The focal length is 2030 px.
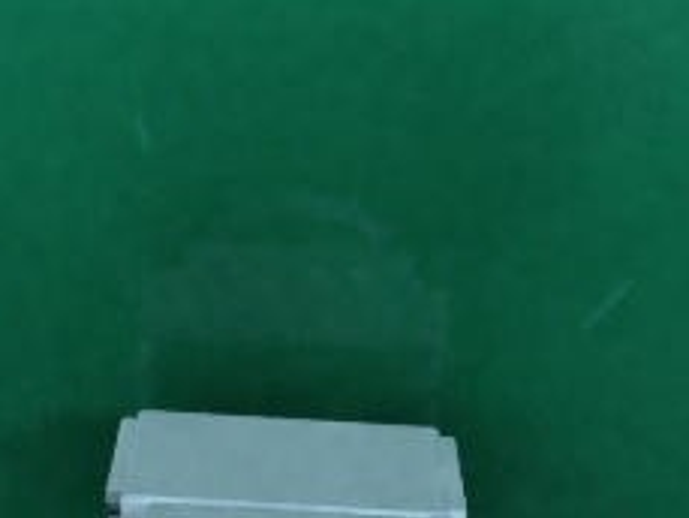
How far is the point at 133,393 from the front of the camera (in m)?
0.247

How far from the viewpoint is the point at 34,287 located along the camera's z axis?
0.795ft

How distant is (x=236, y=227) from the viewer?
24.1 centimetres

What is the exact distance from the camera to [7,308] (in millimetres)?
243

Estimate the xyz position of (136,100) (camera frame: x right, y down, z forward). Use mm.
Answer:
(-24, -18, 235)

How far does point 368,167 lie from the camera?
238 mm

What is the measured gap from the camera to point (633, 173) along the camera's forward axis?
0.238 meters

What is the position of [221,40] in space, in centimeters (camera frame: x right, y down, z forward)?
(-1.4, -2.5, 23.3)

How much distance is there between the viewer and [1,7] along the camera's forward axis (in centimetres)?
23.1

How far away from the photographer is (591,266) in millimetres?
242

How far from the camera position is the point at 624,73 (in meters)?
0.234

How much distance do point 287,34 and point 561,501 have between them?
6.8 cm

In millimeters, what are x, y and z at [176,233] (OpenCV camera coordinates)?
(-20, -3, 241)
